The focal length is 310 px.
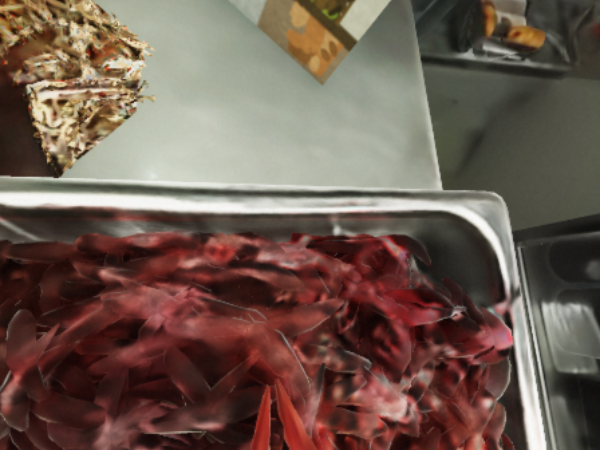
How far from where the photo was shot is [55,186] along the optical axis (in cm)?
11.1

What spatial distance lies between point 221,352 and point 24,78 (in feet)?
0.767

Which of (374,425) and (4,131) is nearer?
(374,425)

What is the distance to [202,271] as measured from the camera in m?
0.141

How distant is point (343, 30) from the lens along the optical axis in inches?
10.52

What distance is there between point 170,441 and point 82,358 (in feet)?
0.151

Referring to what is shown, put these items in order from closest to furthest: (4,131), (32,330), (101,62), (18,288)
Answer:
1. (32,330)
2. (18,288)
3. (4,131)
4. (101,62)

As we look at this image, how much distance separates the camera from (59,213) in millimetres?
110

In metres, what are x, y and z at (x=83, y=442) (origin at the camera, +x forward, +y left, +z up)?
(0.079, 0.068, -0.069)

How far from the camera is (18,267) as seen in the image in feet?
0.356

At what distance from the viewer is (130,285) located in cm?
11.4

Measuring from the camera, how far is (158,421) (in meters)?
0.090

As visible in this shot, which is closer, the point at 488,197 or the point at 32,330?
the point at 32,330

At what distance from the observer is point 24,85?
7.40 inches

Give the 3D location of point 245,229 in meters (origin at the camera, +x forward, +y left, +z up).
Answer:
(0.164, 0.032, -0.004)

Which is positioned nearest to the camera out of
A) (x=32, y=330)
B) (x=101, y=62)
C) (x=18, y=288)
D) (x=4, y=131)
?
(x=32, y=330)

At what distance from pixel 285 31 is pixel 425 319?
0.835 feet

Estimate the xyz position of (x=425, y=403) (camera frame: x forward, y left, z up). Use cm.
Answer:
(17.0, -6.0, -9.4)

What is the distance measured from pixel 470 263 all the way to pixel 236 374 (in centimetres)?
17.1

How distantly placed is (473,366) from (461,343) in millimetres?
20

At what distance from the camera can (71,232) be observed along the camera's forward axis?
0.126 meters

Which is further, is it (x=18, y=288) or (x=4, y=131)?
(x=4, y=131)
